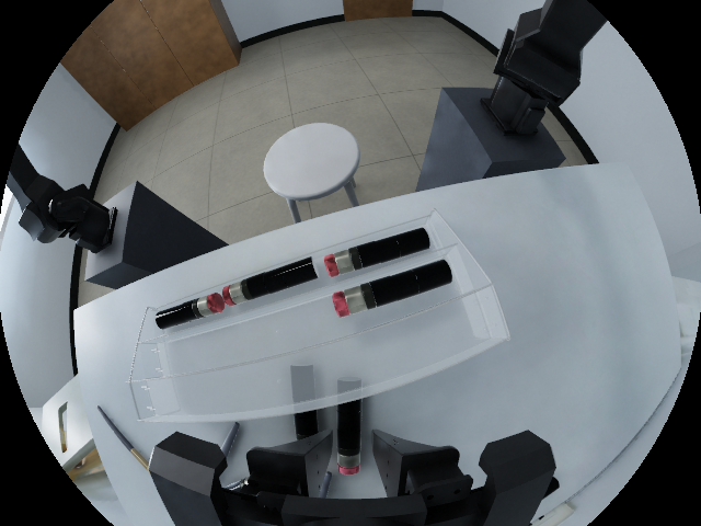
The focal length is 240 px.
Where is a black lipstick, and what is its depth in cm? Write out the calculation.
Position in the image: (273, 277)
Edges: (265, 283), (316, 266)
Span in the image = √((316 − 265)² + (283 − 266)²) = 54 px
True span ≈ 4.2 cm
Depth = focal length × true span / span in the image = 240 × 4.2 / 54 = 18.7 cm
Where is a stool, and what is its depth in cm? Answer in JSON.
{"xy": [298, 160], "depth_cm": 71.0}
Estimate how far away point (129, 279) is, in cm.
28.9
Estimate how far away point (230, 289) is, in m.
0.180
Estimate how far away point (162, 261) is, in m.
0.321
